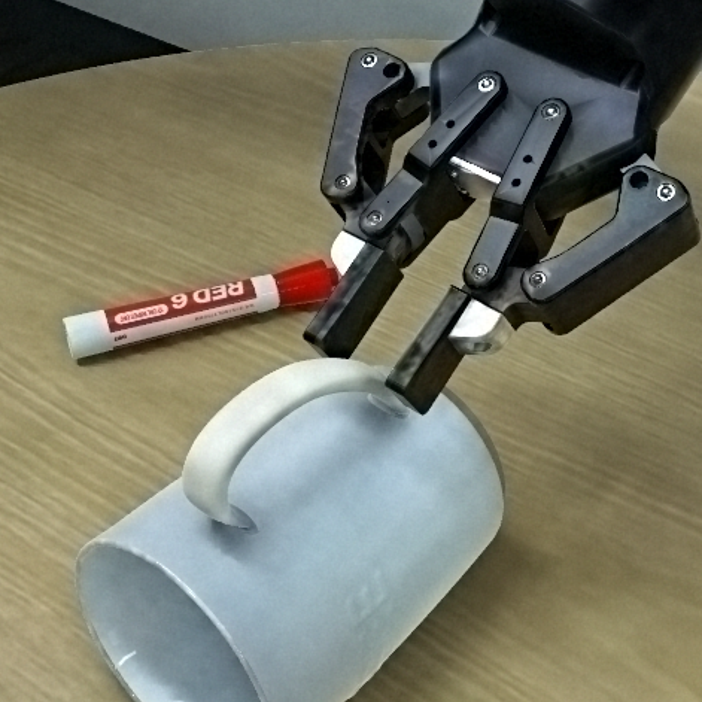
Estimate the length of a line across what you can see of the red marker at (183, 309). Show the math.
Actual span ≈ 9.2 cm
Opposite edges: (67, 339), (277, 286)
Span in pixels = √((277 − 67)² + (339 − 286)²) = 217 px
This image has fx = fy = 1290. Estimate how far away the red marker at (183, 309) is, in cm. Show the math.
Distance from the camera = focal length × actual span / span in pixels = 1290 × 9.2 / 217 = 54.7 cm
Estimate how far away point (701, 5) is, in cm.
42.0
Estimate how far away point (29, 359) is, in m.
0.556
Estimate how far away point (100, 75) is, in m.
0.742
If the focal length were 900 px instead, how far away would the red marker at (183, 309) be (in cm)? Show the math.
Distance from the camera = focal length × actual span / span in pixels = 900 × 9.2 / 217 = 38.2 cm
